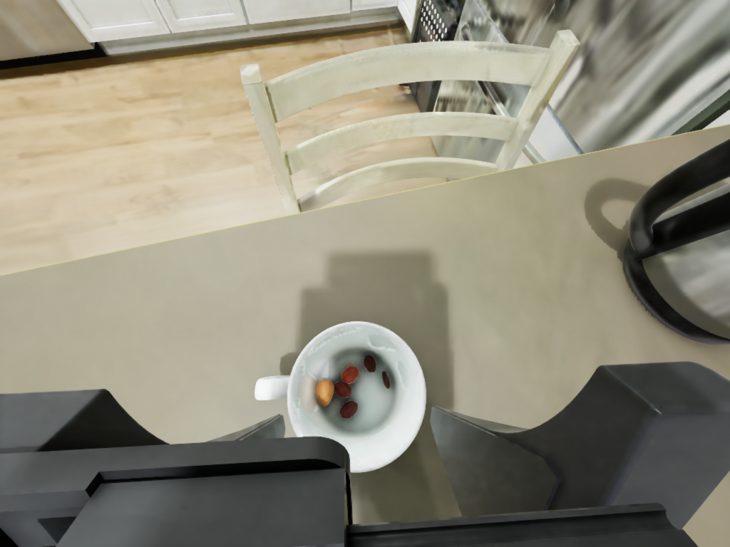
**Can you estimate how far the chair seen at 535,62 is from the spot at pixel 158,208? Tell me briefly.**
About 152.7 centimeters.

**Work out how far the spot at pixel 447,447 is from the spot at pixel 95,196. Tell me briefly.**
Approximately 184.5 centimeters.

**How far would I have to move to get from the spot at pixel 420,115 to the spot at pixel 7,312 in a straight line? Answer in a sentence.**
It's about 57.0 centimeters.

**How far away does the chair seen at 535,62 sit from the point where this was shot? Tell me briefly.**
42.1 centimeters or so.

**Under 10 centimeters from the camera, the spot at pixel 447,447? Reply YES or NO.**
NO

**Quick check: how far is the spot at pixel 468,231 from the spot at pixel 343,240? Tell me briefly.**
approx 13.7 centimeters

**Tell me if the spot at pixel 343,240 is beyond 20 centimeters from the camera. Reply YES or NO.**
YES

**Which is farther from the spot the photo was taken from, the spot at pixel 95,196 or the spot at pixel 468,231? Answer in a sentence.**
The spot at pixel 95,196 is further.

